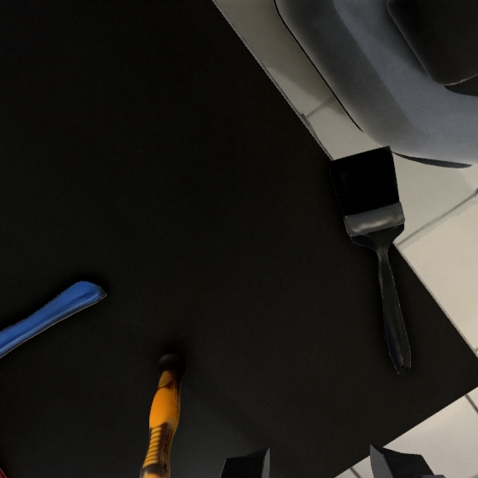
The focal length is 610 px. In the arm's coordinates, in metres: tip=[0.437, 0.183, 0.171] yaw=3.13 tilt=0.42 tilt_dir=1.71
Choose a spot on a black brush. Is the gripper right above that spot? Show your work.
Black brush: pixel (354, 178)
Spot straight below the gripper: (293, 293)
Offset right in the picture: about 0.033 m
Offset up in the picture: about 0.068 m
Picture right, in the arm's axes = (cos(yaw), sin(yaw)) = (cos(3.13), sin(3.13)) = (-1.000, 0.012)
Picture up, in the arm's axes = (-sin(yaw), cos(yaw)) = (-0.012, -1.000)
Move = offset right * picture right + offset up * picture up = 0.033 * (-1.000, 0.012) + 0.068 * (-0.012, -1.000) = (-0.034, -0.068) m
Target = tip + move = (0.437, 0.183) + (-0.034, -0.068) = (0.403, 0.115) m
Length of the move = sqrt((-0.034)^2 + (-0.068)^2) = 0.076 m
Lined up (within 0.02 m)? 0.076 >= 0.02, so no
